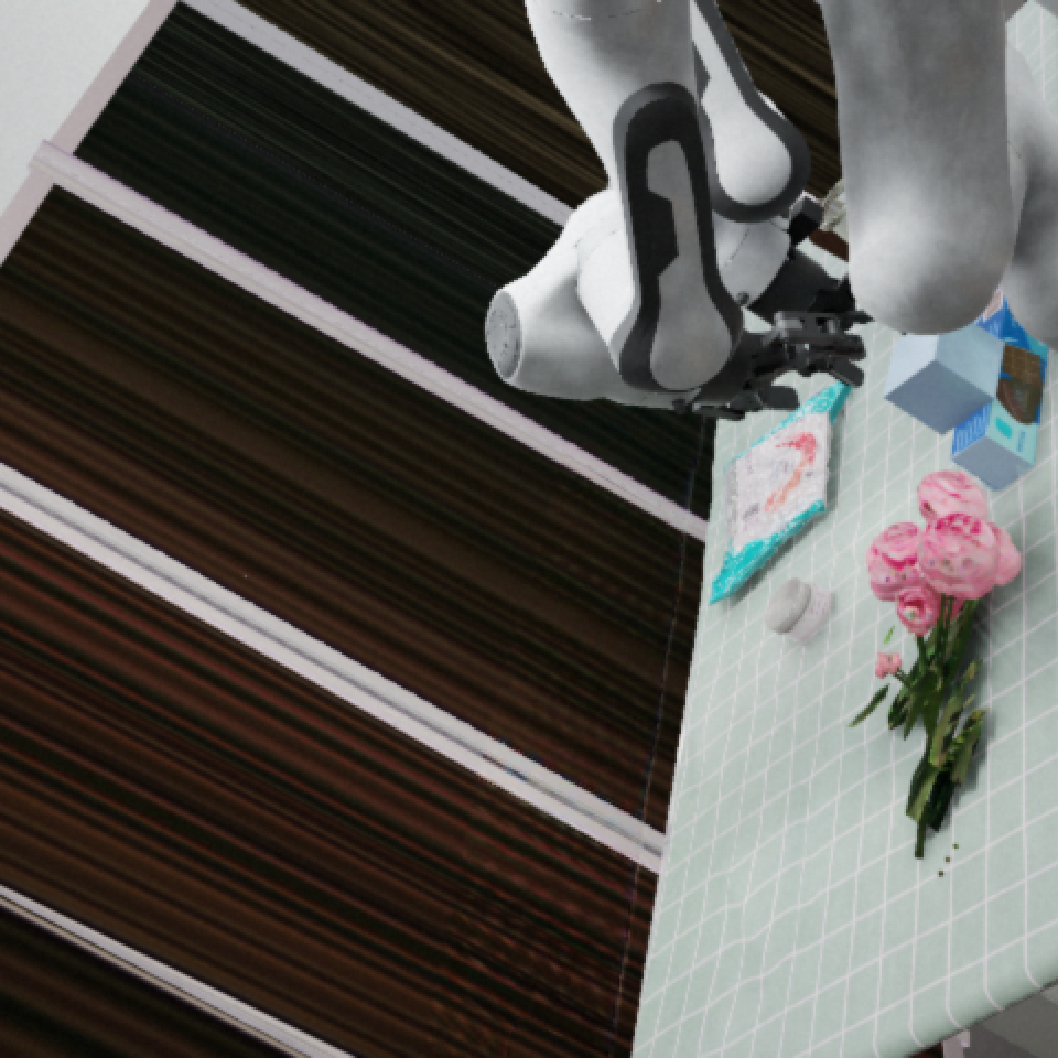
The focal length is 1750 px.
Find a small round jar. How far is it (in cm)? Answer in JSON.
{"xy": [785, 620], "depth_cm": 180.9}
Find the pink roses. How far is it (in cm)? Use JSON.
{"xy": [929, 578], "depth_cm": 151.2}
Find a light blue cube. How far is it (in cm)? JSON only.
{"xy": [959, 378], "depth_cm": 159.7}
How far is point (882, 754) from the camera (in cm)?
157.6
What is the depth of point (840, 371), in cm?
176.8
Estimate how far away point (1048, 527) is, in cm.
152.8
